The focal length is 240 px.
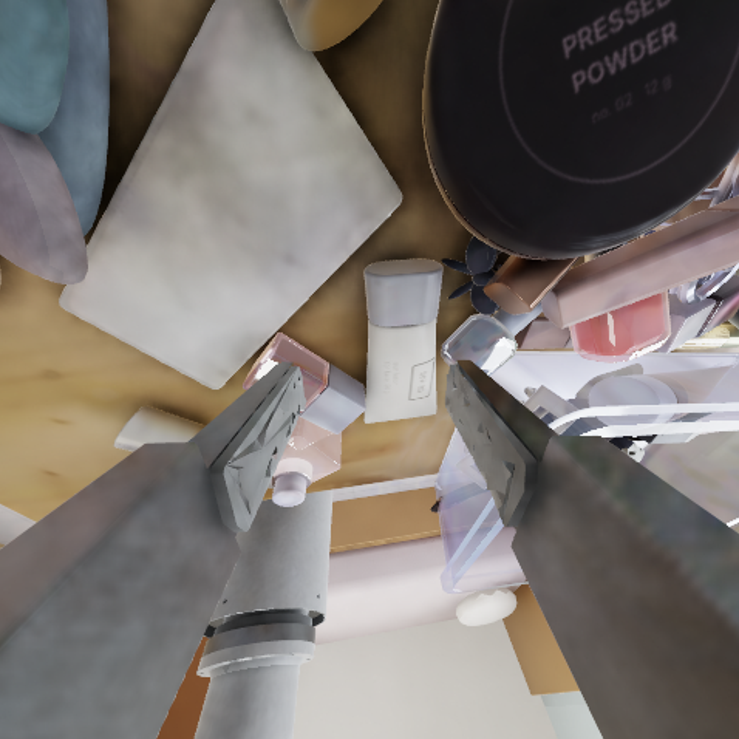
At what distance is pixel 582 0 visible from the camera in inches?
2.13

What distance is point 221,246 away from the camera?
9.9cm

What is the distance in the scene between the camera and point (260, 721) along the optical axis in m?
0.249

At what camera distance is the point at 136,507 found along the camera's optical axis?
0.025 m

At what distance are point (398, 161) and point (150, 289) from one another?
4.61 inches

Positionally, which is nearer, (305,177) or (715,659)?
(715,659)

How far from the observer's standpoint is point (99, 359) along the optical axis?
0.134 m

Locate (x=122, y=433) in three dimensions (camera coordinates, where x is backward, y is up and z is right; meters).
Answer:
(-0.134, -0.034, -0.131)

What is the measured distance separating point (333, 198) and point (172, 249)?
6.8 cm

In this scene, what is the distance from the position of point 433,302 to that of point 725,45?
9.3cm

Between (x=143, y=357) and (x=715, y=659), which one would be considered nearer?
(x=715, y=659)

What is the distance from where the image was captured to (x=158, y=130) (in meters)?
0.079

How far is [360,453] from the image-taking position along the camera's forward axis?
19.9cm

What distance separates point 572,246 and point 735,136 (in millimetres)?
45

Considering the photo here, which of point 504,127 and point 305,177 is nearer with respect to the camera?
point 504,127

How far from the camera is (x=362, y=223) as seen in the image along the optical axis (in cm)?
9.7

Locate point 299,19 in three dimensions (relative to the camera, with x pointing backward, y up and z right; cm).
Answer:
(-5.7, 8.5, -1.6)
